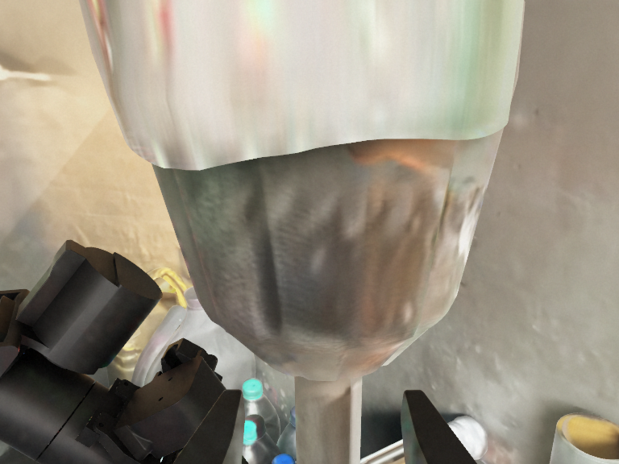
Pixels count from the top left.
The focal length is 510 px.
(1) What's the distance from my viewpoint to the point at (206, 387)? A rough figure will do. Answer in a sentence.
Solution: Measured from the camera, the point at (206, 387) is 32 centimetres away.
(2) Assess if the point at (317, 449) is at a larger distance from the camera than the point at (394, 163). True or false?
Solution: True
(3) From this vantage point, how far off is the point at (26, 301)? A rough figure will do. Answer in a sentence.
Solution: In camera coordinates, the point at (26, 301) has a depth of 31 centimetres.
(4) At what distance from the camera does the point at (206, 381) appear? A rough figure will do. Answer in a sentence.
Solution: In this image, the depth of the point at (206, 381) is roughly 32 centimetres.
